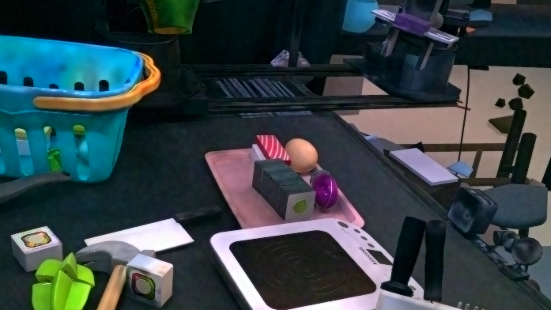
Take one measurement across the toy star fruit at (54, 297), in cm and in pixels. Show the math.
Physical span ≈ 4.8 cm
Edges: (32, 289), (82, 308)
Apparent span = √((82 - 32)² + (308 - 289)²) = 53 px
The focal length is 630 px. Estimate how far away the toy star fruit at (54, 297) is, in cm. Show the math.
Distance = focal length × physical span / apparent span = 630 × 4.8 / 53 = 57.1 cm
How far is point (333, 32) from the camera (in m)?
1.280
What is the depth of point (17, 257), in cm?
61.9
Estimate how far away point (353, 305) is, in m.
0.568
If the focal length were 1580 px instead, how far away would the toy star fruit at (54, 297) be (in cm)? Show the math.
Distance = focal length × physical span / apparent span = 1580 × 4.8 / 53 = 143.1 cm
